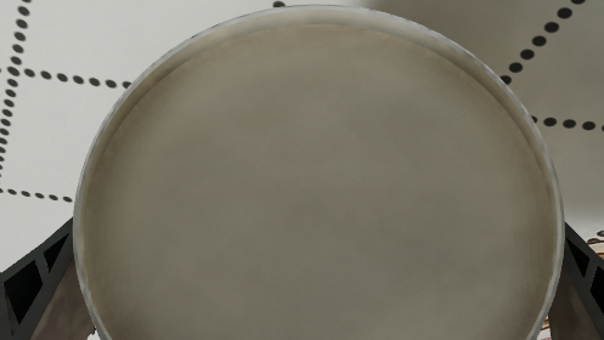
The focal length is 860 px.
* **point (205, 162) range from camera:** 4.6 inches
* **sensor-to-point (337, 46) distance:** 4.9 inches
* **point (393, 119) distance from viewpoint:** 4.7 inches
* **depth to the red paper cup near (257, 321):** 4.2 inches
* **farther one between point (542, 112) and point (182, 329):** Point (542, 112)
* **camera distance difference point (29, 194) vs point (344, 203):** 6.9 inches
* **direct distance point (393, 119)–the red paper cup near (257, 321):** 1.3 inches
